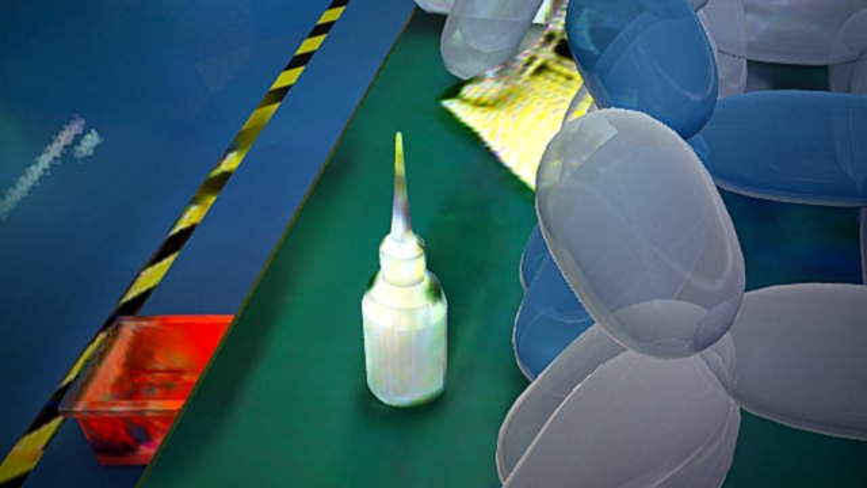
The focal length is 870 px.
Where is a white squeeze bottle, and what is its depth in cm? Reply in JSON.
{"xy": [408, 302], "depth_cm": 33.1}
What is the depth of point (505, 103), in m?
0.541
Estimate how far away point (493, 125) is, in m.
0.529
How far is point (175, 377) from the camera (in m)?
1.401
